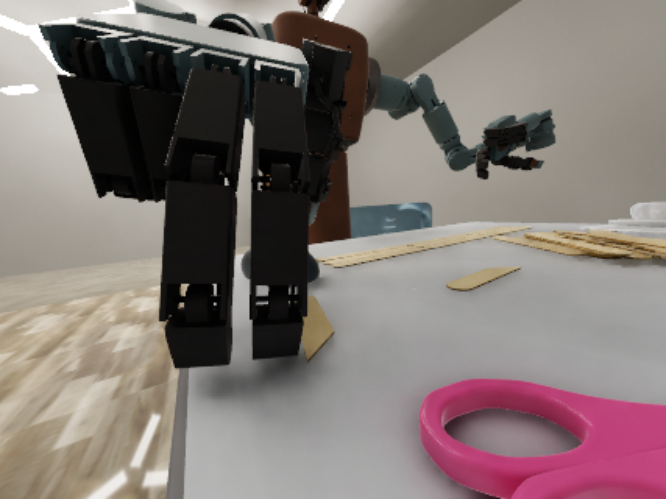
What's the z-distance of the cut stick offcut at 460,286 from the camera? Answer in centimetres.
18.1 centimetres, roughly.
Give me the range from the camera to the spot at 247,443. Answer in centimetres.
The camera is 6.7 centimetres from the spot at 247,443.
How far does the spot at 657,382 lie from the point of view of this shot? Answer in centimetres.
Estimated at 8.6 centimetres.
Which is farther out, the spot at 488,156 or the spot at 64,42?
The spot at 488,156 sits farther back.
What's the range from the camera to the spot at 203,97? Answer in centimetres.
8.8 centimetres or so.
Range to the spot at 300,395? Answer in centimetres.
About 8.4 centimetres.
